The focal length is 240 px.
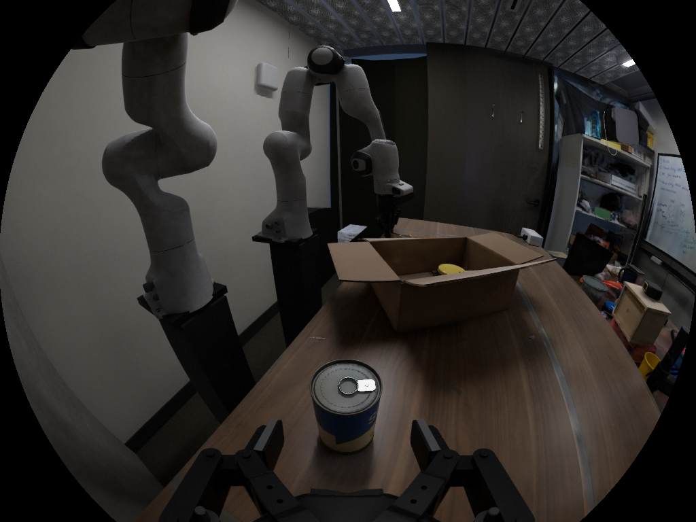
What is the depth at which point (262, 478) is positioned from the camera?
0.067m

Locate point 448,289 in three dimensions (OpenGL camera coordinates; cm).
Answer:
(17.6, -4.9, -39.2)

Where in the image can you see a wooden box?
[615, 312]

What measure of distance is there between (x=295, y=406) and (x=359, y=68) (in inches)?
35.92

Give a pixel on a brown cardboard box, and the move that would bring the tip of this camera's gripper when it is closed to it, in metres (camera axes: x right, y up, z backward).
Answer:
(481, 291), offset (0.258, 0.053, -0.279)

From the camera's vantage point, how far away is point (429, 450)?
3.66 inches

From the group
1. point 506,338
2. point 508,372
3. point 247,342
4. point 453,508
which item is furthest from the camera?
point 247,342

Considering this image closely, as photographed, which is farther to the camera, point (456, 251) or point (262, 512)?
point (456, 251)

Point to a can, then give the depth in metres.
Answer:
[344,428], 0.179 metres

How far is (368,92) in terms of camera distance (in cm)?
66.2

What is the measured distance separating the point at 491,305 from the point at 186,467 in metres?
0.577

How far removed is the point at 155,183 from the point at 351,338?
48.0 cm

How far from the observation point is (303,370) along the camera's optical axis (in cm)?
33.0

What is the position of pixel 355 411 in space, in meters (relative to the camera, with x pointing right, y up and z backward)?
(0.006, -0.125, -0.174)

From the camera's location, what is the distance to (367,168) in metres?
0.742

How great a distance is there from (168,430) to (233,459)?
140.6 cm

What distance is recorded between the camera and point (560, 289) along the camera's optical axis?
0.511 m

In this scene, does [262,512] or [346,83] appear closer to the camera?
[262,512]

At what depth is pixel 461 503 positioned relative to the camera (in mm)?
135

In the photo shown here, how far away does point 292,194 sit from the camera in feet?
2.599
